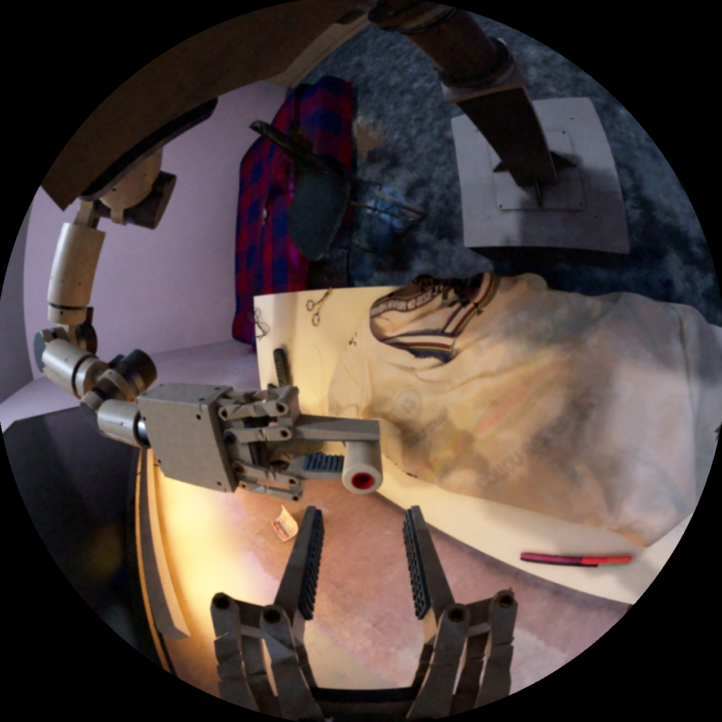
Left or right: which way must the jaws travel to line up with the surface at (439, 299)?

Right

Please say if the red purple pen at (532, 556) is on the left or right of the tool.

Right

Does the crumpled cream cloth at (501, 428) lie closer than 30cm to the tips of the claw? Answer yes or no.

Yes

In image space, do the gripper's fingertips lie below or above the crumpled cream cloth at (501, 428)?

Below

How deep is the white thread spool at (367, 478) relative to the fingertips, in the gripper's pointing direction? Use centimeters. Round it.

About 4cm

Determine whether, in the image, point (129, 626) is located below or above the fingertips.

Below

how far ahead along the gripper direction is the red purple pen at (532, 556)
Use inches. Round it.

About 2in

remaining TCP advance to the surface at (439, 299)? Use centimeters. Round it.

About 20cm

